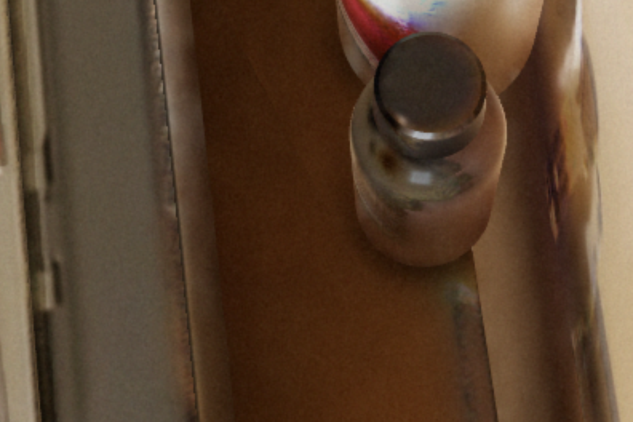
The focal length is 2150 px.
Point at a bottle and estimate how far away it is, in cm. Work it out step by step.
Location: (403, 210)
Endpoints: (353, 170), (498, 174)
Size in the image = sqrt((498 - 353)^2 + (174 - 170)^2) = 145 px
True size ≈ 4.3 cm
Depth = focal length * true size / size in the image = 2150 * 4.3 / 145 = 63.8 cm
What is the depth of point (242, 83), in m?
0.743
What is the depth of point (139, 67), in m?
0.582
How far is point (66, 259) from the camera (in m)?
0.573
